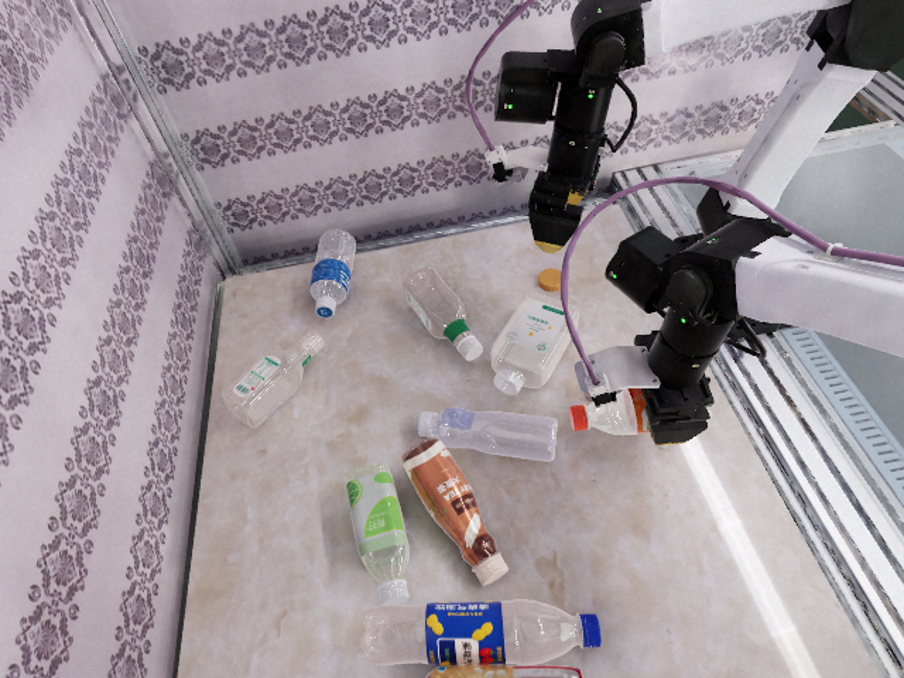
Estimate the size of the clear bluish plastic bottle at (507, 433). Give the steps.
Physical size ~ 15.9 cm
Endpoints: (427, 424), (556, 440)
Apparent size = sqrt((556 - 427)**2 + (440 - 424)**2) = 130 px
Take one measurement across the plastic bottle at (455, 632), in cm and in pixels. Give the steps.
Physical size ~ 21.7 cm
Endpoints: (366, 632), (587, 632)
Apparent size = 587 - 366 = 221 px
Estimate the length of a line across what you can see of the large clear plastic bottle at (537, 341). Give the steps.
Physical size ~ 8.8 cm
Endpoints: (505, 323), (562, 355)
Apparent size = sqrt((562 - 505)**2 + (355 - 323)**2) = 65 px
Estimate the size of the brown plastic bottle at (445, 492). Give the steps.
Physical size ~ 15.7 cm
Endpoints: (415, 443), (489, 562)
Apparent size = sqrt((489 - 415)**2 + (562 - 443)**2) = 140 px
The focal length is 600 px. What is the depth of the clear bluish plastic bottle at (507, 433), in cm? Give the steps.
Depth = focal length * physical size / apparent size = 600 * 15.9 / 130 = 73.4 cm
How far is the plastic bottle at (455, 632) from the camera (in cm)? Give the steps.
Depth = focal length * physical size / apparent size = 600 * 21.7 / 221 = 58.9 cm
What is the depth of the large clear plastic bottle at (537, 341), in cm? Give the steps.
Depth = focal length * physical size / apparent size = 600 * 8.8 / 65 = 81.2 cm
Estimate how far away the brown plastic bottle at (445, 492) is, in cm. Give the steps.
Depth = focal length * physical size / apparent size = 600 * 15.7 / 140 = 67.3 cm
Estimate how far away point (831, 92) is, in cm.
61.7
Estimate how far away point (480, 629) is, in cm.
58.4
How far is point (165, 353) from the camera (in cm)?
82.3
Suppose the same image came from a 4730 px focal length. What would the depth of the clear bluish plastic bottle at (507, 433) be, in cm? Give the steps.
Depth = focal length * physical size / apparent size = 4730 * 15.9 / 130 = 578.5 cm
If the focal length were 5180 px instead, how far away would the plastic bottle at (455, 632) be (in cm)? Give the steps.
Depth = focal length * physical size / apparent size = 5180 * 21.7 / 221 = 508.6 cm
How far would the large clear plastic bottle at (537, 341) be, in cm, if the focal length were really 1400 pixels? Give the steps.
Depth = focal length * physical size / apparent size = 1400 * 8.8 / 65 = 189.5 cm
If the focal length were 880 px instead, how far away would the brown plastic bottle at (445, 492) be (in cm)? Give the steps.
Depth = focal length * physical size / apparent size = 880 * 15.7 / 140 = 98.7 cm
